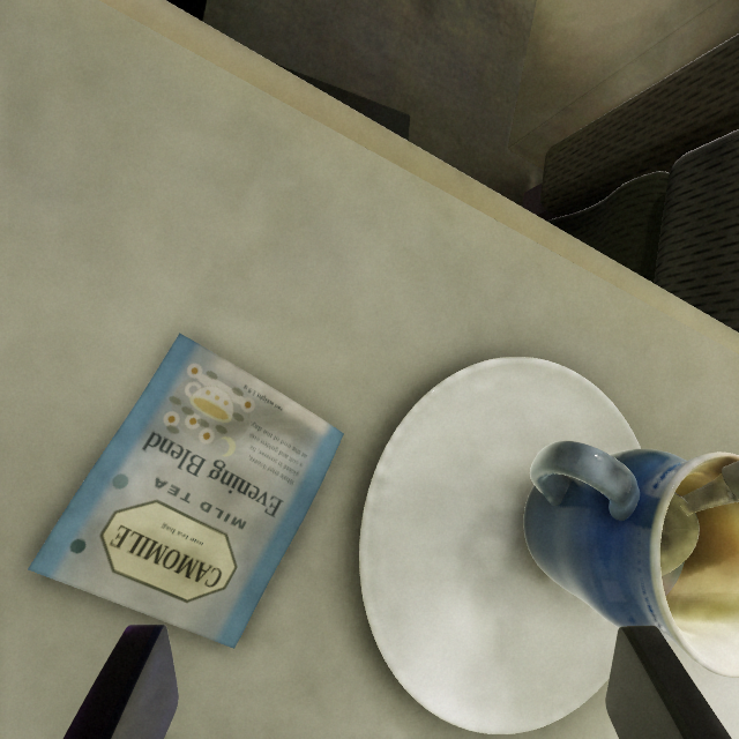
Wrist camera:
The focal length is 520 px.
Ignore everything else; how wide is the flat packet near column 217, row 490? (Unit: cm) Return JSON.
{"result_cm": 6.5}
